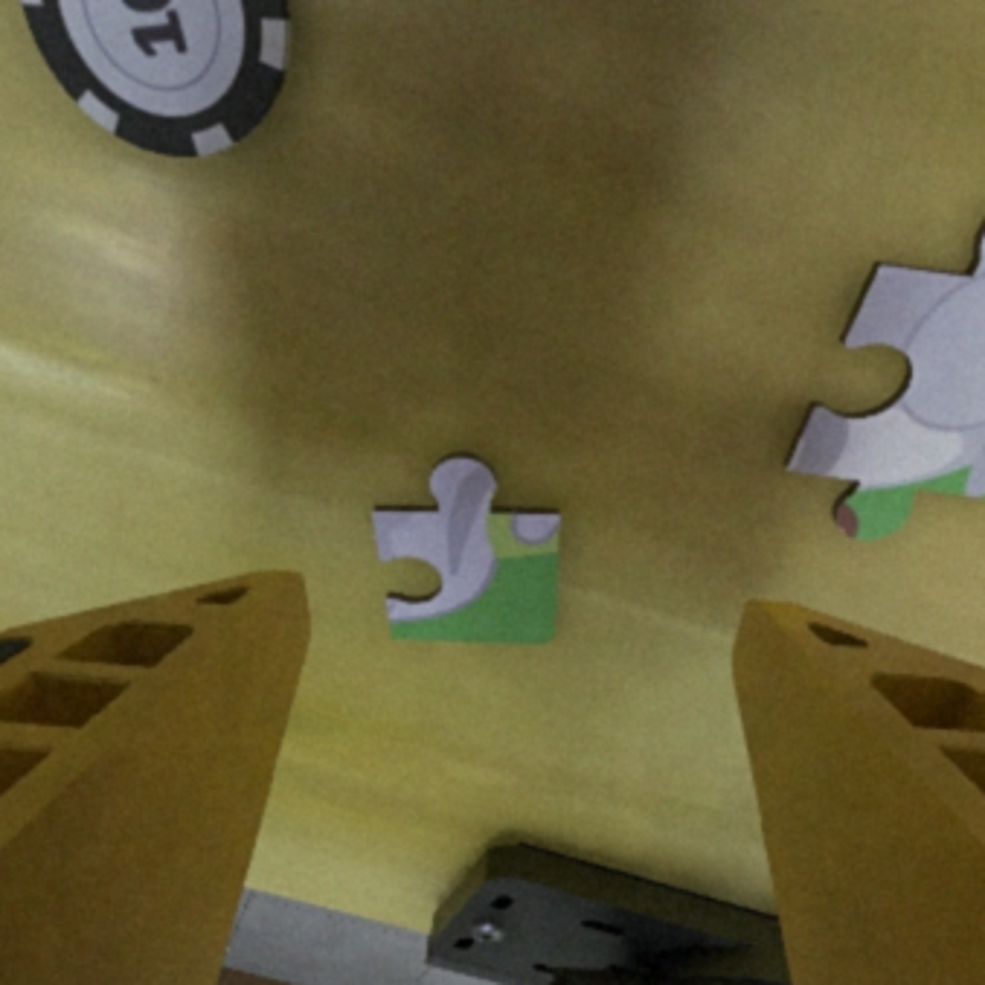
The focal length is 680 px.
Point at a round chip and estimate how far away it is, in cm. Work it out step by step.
Pixel: (132, 42)
Endpoints: (23, 13), (289, 13)
Span in the image = 289 - 23 = 266 px
True span ≈ 4.1 cm
Depth = focal length · true span / span in the image = 680 · 4.1 / 266 = 10.5 cm
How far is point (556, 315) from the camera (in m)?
0.123
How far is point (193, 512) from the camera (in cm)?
15.7
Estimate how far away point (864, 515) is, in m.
0.137
